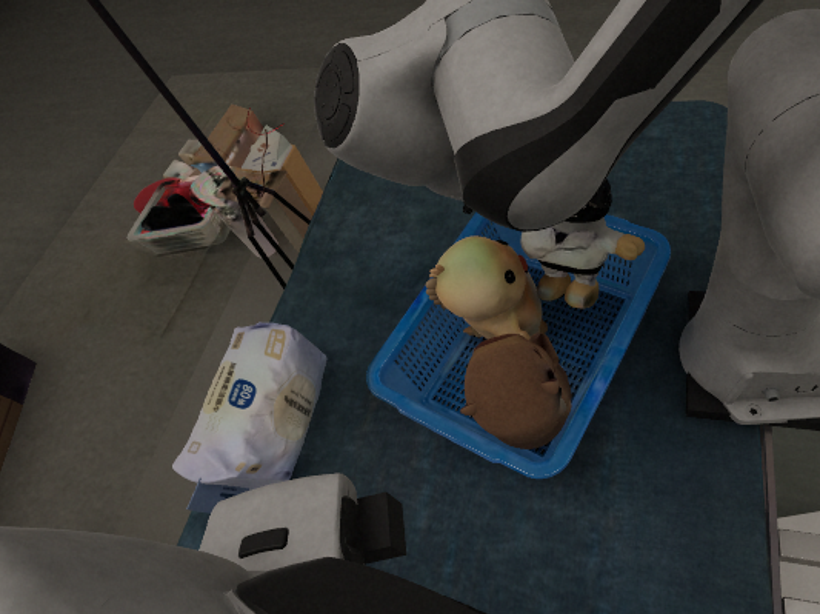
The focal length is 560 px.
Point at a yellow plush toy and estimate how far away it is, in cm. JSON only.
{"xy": [476, 273], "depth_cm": 63.3}
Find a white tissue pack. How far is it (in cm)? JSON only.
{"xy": [277, 374], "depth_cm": 69.1}
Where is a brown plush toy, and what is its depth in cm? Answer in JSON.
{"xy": [526, 396], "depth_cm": 55.6}
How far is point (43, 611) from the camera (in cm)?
9.6
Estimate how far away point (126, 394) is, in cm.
180.1
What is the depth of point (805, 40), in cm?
41.3
